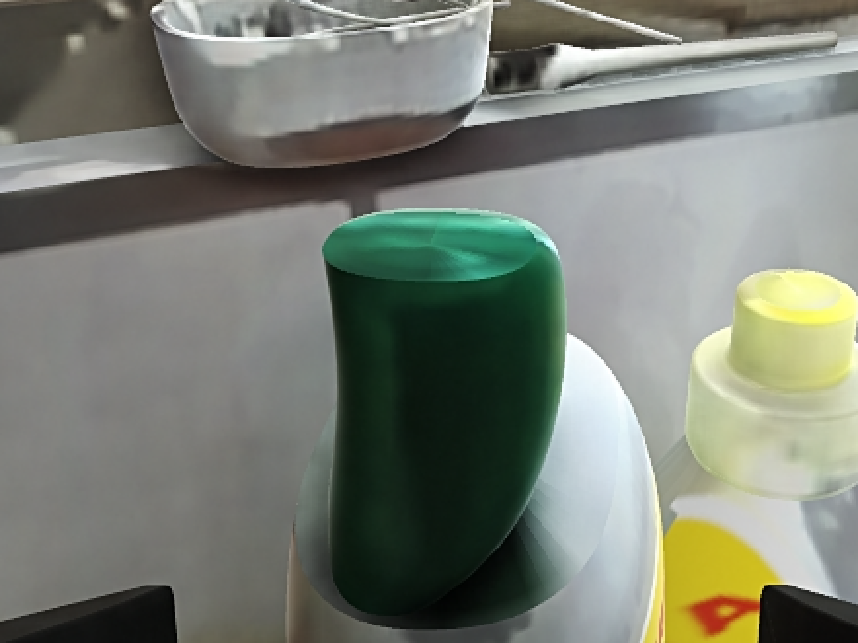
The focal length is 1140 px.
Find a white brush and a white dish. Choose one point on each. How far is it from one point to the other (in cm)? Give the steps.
White brush: at (564, 71), depth: about 36.7 cm
White dish: at (334, 76), depth: about 29.3 cm
Difference across the image: about 6.6 cm
Depth difference = 36.7 - 29.3 = 7.4 cm
Distance = sqrt(difference across the image^2 + depth difference^2) = sqrt(6.6^2 + 7.4^2) = 9.9 cm
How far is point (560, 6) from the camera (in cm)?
33.0
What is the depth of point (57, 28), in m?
0.32
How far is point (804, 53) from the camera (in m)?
0.41
